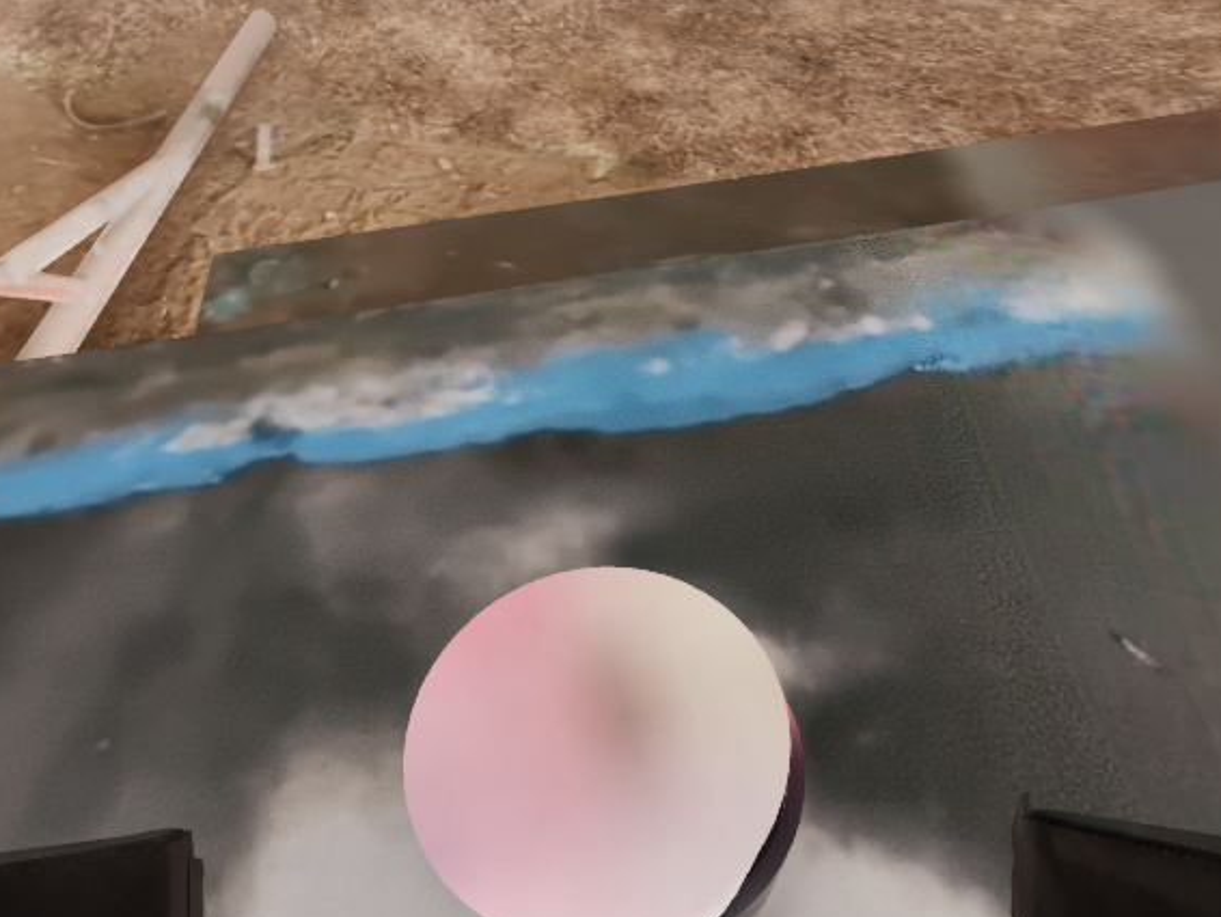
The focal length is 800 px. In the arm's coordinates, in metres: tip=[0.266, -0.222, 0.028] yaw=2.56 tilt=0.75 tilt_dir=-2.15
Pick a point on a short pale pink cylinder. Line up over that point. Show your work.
Short pale pink cylinder: at (643, 728)
Going straight down, the gripper lands at: (617, 908)
Gap right in the picture: about 0.003 m
Gap up in the picture: about 0.022 m
Picture right, in the arm's axes = (cos(yaw), sin(yaw)) = (cos(2.56), sin(2.56)) = (-0.836, 0.549)
Picture up, in the arm's axes = (-sin(yaw), cos(yaw)) = (-0.549, -0.836)
Move = gap right * picture right + gap up * picture up = 0.003 * (-0.836, 0.549) + 0.022 * (-0.549, -0.836) = (-0.015, -0.017) m
Goal = tip + move = (0.266, -0.222) + (-0.015, -0.017) = (0.251, -0.239) m
Distance to move = sqrt((-0.015)^2 + (-0.017)^2) = 0.023 m
Lined up before the move (within 0.02 m)? 0.023 >= 0.02, so no
